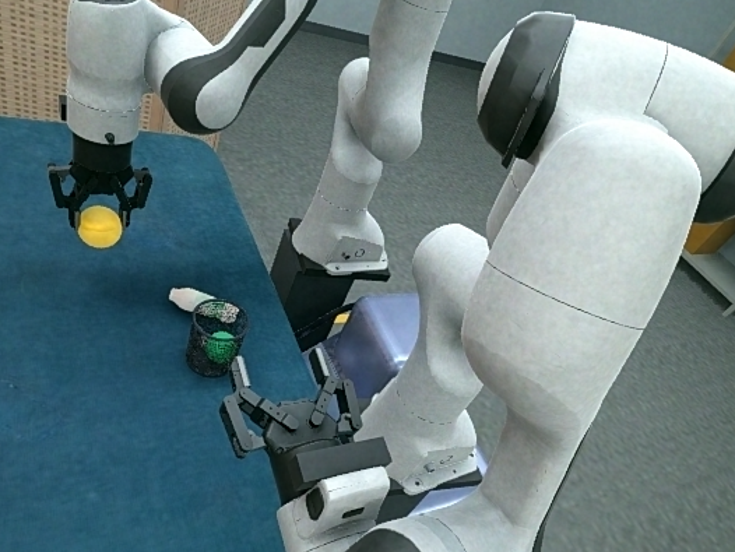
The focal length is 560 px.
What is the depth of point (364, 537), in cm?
44.7
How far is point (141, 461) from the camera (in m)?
0.773
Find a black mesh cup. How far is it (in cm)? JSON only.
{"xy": [197, 361], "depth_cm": 88.6}
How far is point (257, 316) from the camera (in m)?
1.044
